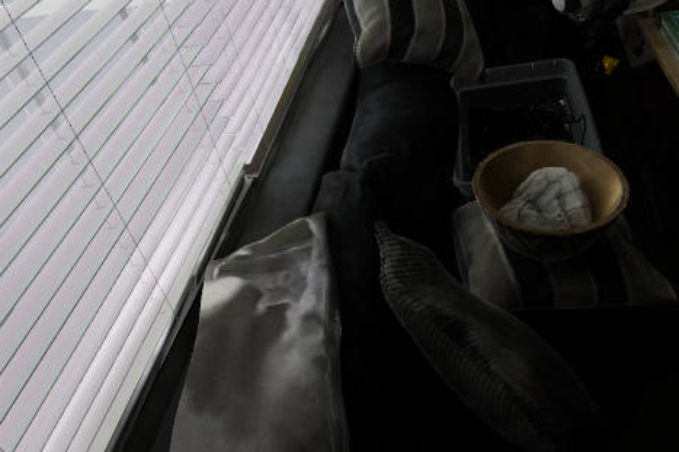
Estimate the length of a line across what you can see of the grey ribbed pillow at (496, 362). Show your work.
True size: about 17.3 cm
Opposite edges: (461, 398), (531, 328)
Size in pixels = sqrt((531 - 461)^2 + (398 - 328)^2) = 99 px
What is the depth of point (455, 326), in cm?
96.6
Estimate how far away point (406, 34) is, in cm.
164.4
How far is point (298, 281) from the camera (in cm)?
106.0
